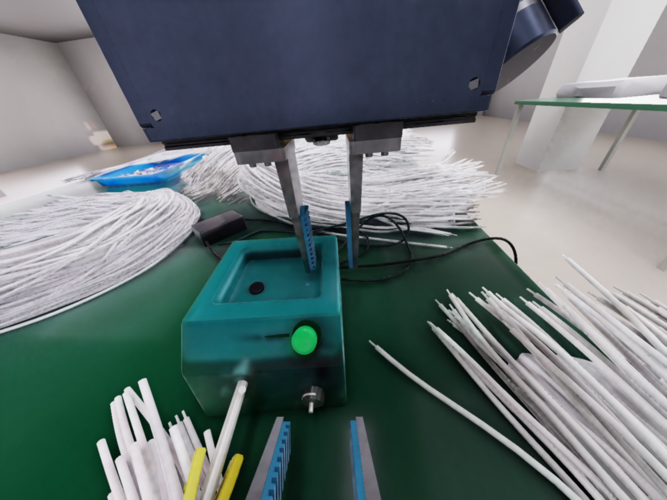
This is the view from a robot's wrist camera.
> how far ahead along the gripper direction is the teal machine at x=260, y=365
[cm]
2.2
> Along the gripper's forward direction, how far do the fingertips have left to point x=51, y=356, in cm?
9.1
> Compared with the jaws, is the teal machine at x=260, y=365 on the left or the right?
left
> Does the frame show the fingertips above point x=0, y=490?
yes
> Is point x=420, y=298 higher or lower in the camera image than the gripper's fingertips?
higher
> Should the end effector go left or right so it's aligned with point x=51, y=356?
left
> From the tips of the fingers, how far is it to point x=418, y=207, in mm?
302
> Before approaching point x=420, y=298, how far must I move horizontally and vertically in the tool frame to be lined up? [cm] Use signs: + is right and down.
(9.6, -4.0)
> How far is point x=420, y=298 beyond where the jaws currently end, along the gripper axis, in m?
0.113
